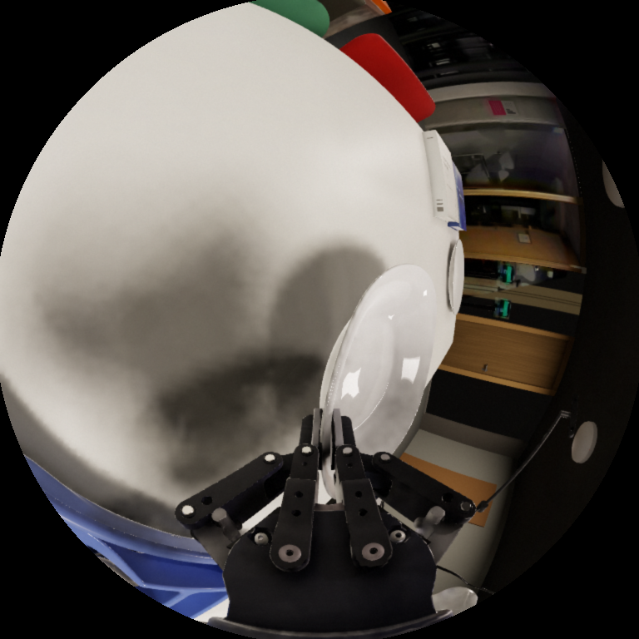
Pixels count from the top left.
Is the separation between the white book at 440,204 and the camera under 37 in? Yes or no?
Yes
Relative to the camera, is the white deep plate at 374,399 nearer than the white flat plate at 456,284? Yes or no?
Yes
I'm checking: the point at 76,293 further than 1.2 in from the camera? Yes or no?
Yes
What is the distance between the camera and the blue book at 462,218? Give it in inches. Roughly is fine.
Somewhere near 24 in.
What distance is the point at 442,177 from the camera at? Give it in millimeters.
About 409 mm from the camera.
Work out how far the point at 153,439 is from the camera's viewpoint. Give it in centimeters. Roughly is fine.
Looks like 11 cm.
